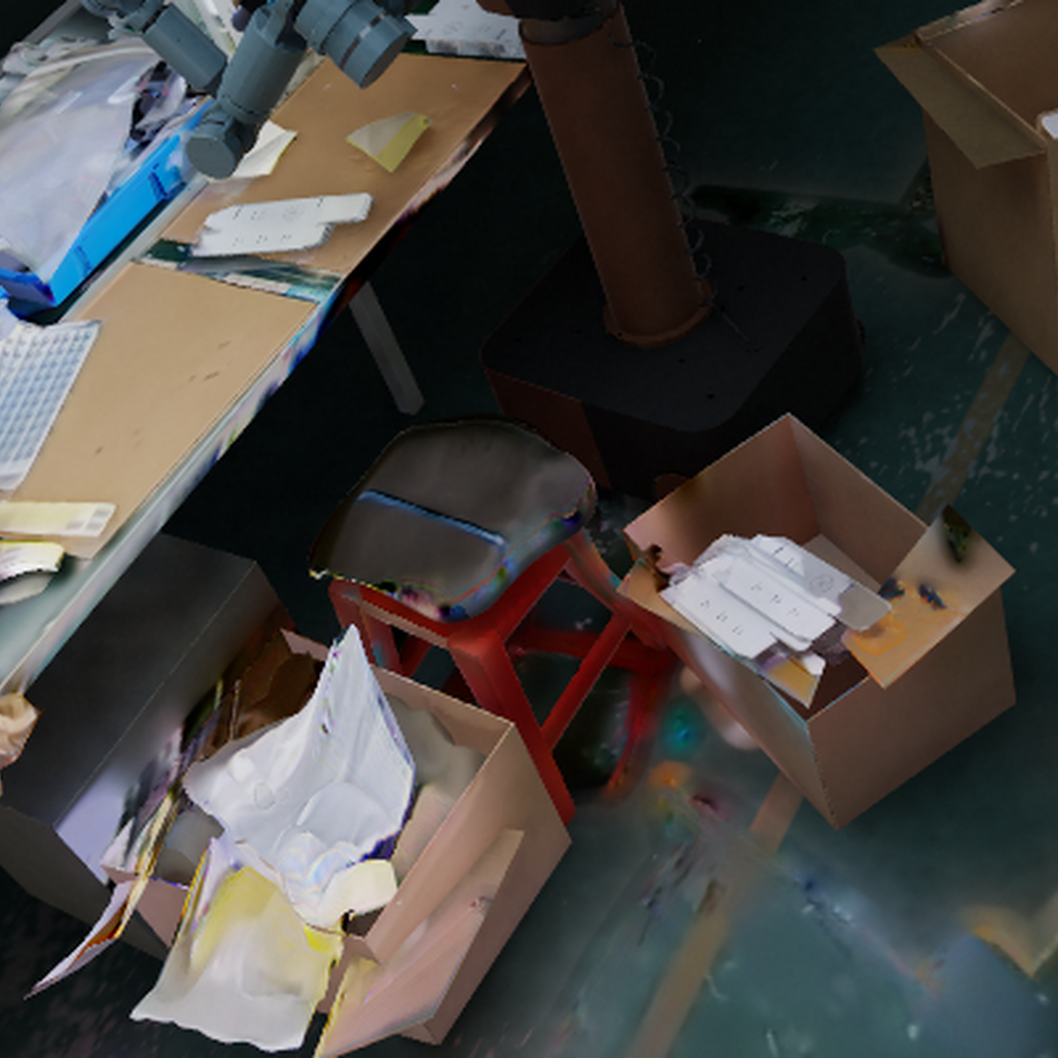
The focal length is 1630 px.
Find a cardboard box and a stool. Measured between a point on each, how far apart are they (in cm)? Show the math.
Cardboard box: pixel (845, 538), depth ≈ 263.6 cm
Stool: pixel (453, 540), depth ≈ 228.6 cm
Gap across the image ≈ 62.0 cm
Depth gap = 263.6 − 228.6 = 35.0 cm
Distance = √(gap across the image² + depth gap²) = √(62.0² + 35.0²) = 71.2 cm
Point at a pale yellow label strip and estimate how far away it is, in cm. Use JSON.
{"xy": [78, 517], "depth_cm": 217.3}
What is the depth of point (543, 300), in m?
2.912
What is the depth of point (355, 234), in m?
2.428
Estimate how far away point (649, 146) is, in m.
2.510
